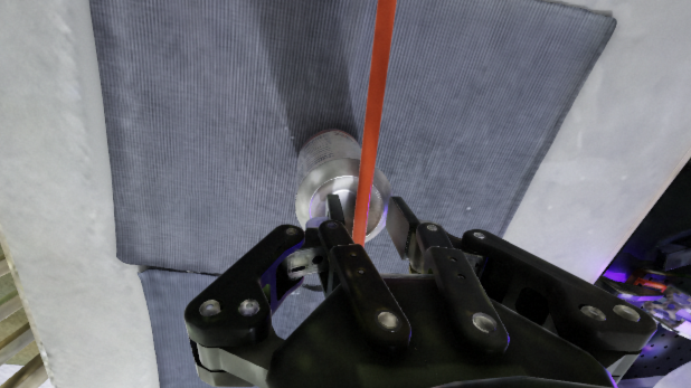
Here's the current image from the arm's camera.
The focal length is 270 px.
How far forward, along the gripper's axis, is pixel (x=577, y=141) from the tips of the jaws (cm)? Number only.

13

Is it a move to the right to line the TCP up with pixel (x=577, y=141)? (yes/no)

Yes

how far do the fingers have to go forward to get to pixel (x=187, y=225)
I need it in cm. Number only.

12

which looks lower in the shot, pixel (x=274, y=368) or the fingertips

Pixel (x=274, y=368)

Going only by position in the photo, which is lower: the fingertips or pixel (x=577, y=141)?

The fingertips

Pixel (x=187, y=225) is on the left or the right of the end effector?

left

